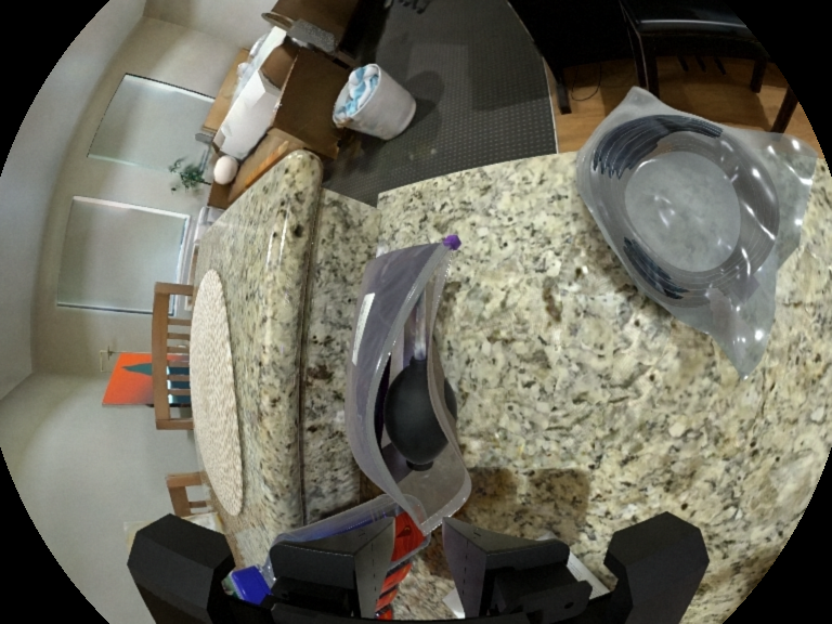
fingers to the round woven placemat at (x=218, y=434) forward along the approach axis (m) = 0.187
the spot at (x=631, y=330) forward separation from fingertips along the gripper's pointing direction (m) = 0.007
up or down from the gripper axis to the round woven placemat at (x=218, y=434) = down
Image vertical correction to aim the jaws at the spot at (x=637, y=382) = up
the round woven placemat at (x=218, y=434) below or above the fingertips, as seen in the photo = above
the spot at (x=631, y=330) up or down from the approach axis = up
